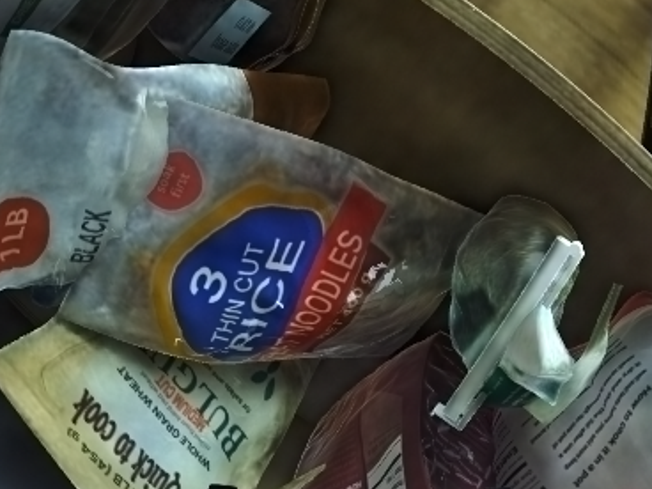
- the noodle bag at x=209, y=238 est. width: 119mm
